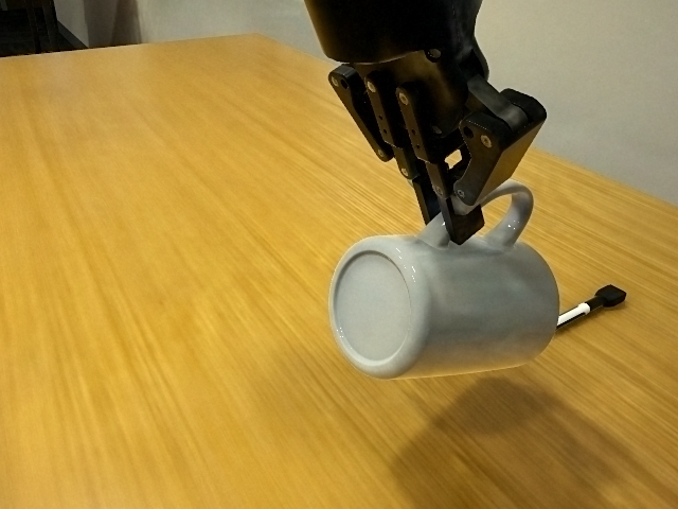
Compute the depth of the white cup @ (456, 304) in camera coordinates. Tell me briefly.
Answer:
The white cup @ (456, 304) sits about 31.8 centimeters away.
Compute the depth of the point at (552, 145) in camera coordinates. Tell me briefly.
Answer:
The point at (552, 145) sits about 104.3 centimeters away.
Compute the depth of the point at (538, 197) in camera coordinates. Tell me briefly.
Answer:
The point at (538, 197) sits about 74.1 centimeters away.
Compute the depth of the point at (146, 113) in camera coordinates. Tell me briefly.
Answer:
The point at (146, 113) sits about 99.8 centimeters away.
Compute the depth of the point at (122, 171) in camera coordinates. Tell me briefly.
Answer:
The point at (122, 171) sits about 78.5 centimeters away.
